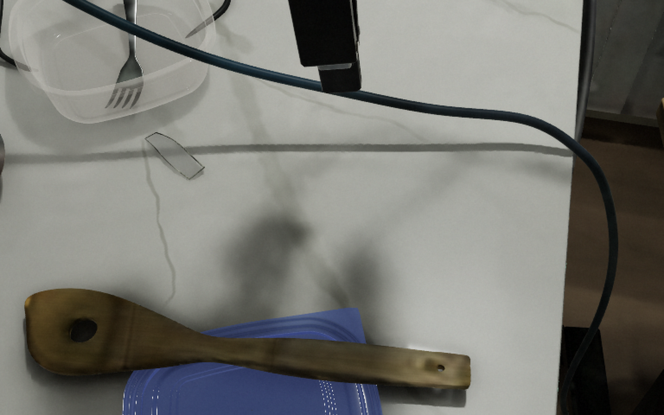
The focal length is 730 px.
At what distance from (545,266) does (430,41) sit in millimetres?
256

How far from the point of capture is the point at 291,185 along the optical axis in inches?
22.77

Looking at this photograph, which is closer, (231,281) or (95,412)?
(95,412)

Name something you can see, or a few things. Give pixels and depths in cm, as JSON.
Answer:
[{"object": "wooden spatula", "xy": [118, 330], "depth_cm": 48.6}]

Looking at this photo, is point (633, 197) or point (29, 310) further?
point (633, 197)

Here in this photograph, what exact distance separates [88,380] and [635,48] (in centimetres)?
141.1

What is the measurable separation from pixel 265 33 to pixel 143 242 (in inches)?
9.86

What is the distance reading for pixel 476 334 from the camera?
0.498 m

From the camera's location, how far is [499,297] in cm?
51.5

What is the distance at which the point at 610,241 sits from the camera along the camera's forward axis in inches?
26.30

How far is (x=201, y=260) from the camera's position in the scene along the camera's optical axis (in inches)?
21.15

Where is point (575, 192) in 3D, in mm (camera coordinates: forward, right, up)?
(1722, 575, 36)

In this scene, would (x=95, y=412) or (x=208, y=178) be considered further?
(x=208, y=178)

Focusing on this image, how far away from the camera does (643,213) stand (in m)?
1.683

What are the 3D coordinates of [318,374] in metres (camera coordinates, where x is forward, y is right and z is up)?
(0.464, -0.009, -0.107)

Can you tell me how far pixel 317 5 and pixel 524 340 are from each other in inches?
11.25

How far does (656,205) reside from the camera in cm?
169.6

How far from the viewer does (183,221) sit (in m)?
0.559
